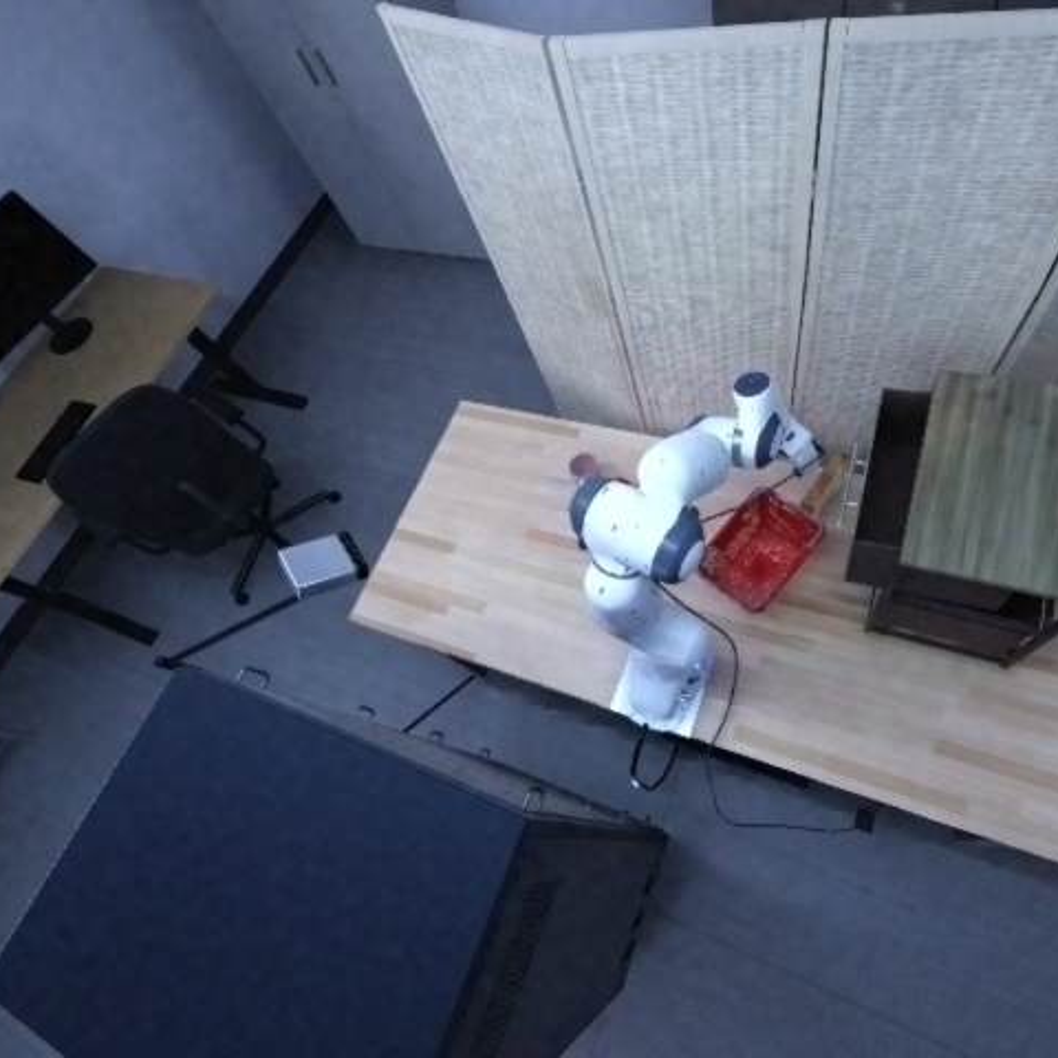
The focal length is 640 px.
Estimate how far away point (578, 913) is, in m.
1.131
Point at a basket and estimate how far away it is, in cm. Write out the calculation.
Location: (754, 574)
Opposite edges: (723, 594), (794, 505)
Span in pixels = √((794 - 723)² + (594 - 505)²) = 114 px
Real span ≈ 28.2 cm
Depth = focal length · real span / span in pixels = 640 · 28.2 / 114 = 158.3 cm
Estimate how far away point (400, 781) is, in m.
0.836
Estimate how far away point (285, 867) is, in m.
0.818
